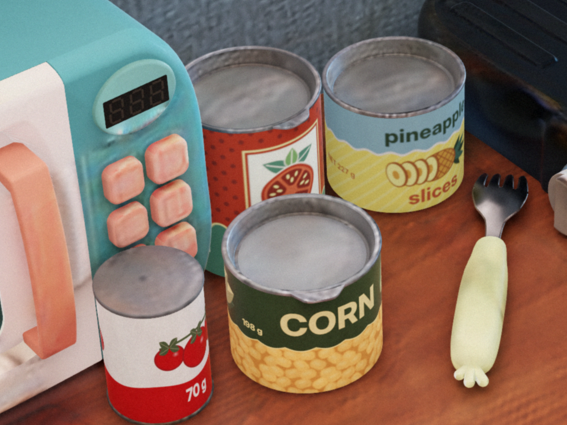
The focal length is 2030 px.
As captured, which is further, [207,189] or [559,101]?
[559,101]

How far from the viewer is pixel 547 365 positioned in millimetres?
858

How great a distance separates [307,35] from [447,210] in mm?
129

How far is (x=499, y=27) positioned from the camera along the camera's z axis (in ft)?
3.238

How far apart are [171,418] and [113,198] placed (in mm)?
95

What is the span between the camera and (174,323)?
31.83 inches

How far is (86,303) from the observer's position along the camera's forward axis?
84.5 centimetres

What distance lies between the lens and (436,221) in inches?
37.02

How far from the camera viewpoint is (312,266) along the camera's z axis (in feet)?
2.757

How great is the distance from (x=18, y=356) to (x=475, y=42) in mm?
284

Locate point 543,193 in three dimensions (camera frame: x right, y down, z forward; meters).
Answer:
(0.122, -0.009, 0.953)

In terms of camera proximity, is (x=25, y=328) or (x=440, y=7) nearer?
(x=25, y=328)

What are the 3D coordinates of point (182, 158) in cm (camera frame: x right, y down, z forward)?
(-4.1, -2.2, 83.1)

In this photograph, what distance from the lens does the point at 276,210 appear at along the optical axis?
2.844ft

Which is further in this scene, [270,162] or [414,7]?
[414,7]

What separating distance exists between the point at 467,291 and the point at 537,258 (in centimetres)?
5.9

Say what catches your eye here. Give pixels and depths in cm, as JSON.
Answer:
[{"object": "pineapple can", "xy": [397, 121], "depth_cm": 91.4}]

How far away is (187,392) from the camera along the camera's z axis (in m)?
0.833
